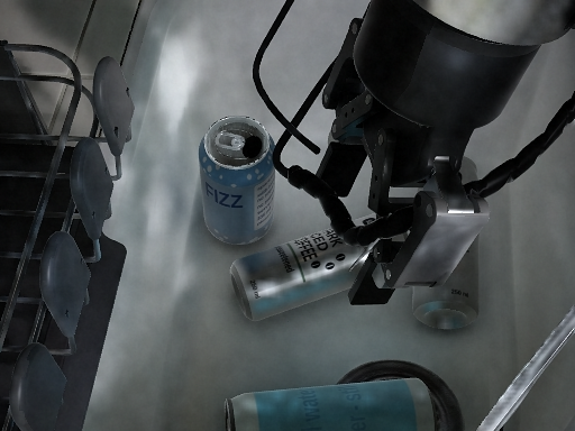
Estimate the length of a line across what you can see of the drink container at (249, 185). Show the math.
True size ≈ 6.3 cm
Edge pixels: (201, 180), (274, 180)
Size in pixels = 274 − 201 = 73 px
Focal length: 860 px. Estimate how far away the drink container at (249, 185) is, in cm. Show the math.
Distance = focal length × true size / size in pixels = 860 × 6.3 / 73 = 74.2 cm
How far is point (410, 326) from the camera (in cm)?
76.0
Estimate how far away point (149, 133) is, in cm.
68.2
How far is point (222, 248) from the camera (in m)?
0.804
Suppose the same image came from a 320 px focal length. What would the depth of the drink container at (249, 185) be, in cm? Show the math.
Distance = focal length × true size / size in pixels = 320 × 6.3 / 73 = 27.6 cm
